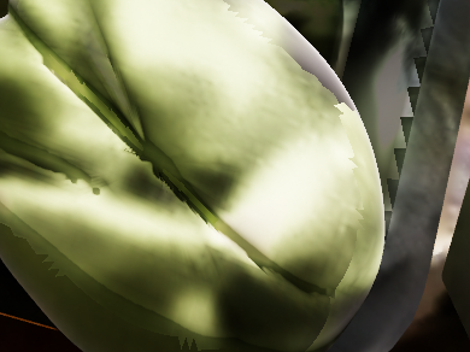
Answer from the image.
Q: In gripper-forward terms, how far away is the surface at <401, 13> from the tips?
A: Around 7.2 centimetres.
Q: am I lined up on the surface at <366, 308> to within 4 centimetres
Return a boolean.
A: False
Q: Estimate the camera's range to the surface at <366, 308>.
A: Around 11.4 centimetres.
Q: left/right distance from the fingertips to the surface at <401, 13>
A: Right by 4.9 centimetres.
